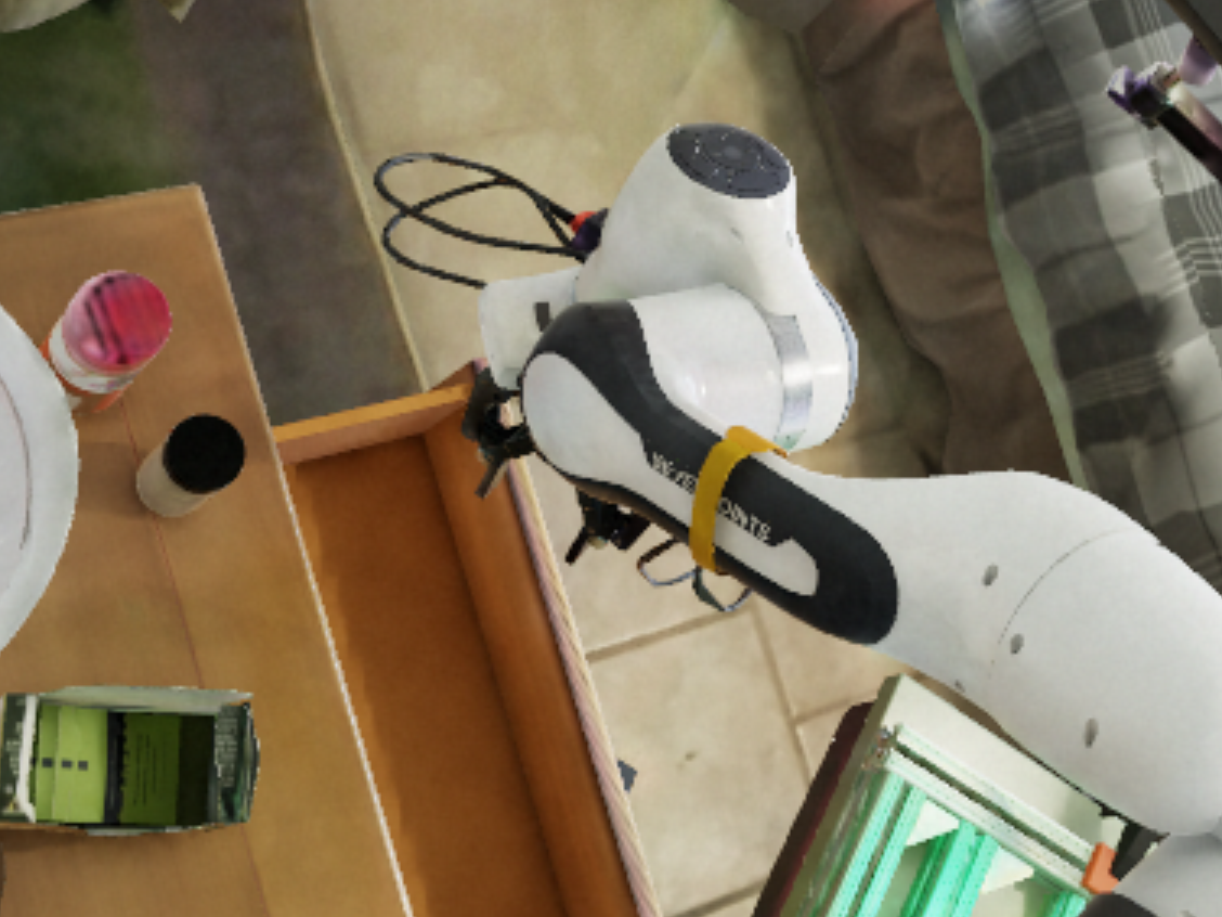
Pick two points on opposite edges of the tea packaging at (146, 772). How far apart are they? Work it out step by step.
Physical size ≈ 6.1 cm
Edge pixels: (144, 822), (149, 716)
Size in the image = sqrt((149 - 144)^2 + (822 - 716)^2) = 106 px
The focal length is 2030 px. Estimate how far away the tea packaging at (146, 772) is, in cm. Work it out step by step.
Distance from the camera = focal length * physical size / size in the image = 2030 * 6.1 / 106 = 116.8 cm
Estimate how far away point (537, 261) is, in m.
2.405
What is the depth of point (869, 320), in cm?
262.0
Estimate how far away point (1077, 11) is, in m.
2.107
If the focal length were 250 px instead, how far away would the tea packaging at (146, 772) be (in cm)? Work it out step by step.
Distance from the camera = focal length * physical size / size in the image = 250 * 6.1 / 106 = 14.4 cm
